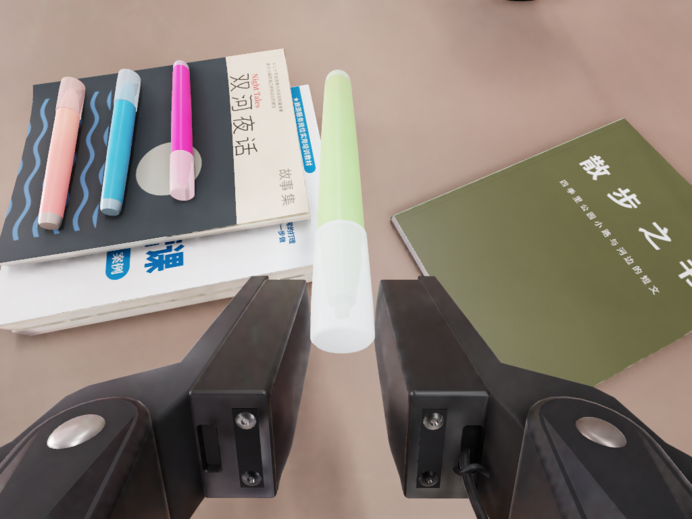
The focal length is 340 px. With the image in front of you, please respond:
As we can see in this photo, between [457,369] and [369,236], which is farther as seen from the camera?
[369,236]

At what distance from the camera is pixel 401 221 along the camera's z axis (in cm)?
27.5

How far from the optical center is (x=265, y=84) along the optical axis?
28.1cm

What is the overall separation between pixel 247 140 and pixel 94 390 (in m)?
0.24

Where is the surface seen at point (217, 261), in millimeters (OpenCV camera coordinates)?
(-90, 1, 237)

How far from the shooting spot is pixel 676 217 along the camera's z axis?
0.27 meters

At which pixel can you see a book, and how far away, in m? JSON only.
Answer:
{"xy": [30, 331], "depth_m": 0.245}

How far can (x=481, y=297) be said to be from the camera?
0.25 m

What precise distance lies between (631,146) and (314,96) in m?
0.29

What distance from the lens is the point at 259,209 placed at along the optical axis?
234 millimetres

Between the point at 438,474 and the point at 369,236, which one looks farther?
the point at 369,236

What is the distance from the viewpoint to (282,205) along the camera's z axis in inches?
9.24

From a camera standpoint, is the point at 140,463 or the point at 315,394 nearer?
the point at 140,463

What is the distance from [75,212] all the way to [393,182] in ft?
0.80

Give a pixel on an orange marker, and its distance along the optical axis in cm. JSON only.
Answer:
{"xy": [56, 204], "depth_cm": 22.9}

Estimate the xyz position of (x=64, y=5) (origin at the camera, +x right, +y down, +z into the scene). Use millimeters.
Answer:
(-333, -300, 402)

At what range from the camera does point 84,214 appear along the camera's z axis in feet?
0.78

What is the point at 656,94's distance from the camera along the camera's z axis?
1.108ft

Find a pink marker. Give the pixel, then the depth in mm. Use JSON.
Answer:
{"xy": [184, 95], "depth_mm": 263}

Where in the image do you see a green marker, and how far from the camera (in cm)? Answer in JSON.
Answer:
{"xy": [333, 155], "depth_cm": 11.4}

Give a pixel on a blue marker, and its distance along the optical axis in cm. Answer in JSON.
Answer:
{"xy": [126, 125], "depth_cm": 25.2}

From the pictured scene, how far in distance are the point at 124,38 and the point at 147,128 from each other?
20.4cm
